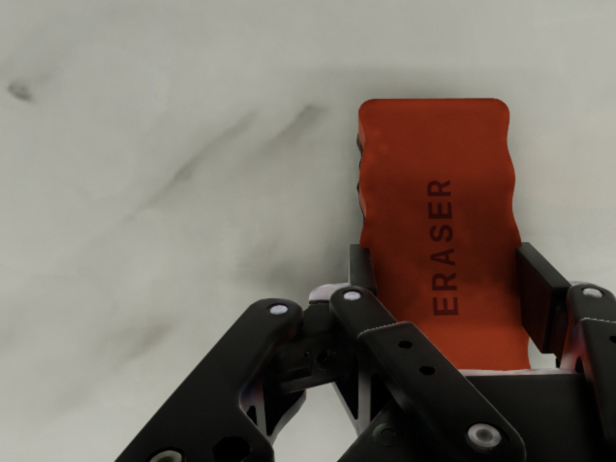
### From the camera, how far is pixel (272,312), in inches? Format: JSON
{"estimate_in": 4.6}

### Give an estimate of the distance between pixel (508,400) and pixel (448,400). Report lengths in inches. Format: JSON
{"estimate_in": 0.7}

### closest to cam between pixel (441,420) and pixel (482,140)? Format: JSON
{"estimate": "pixel (441,420)"}

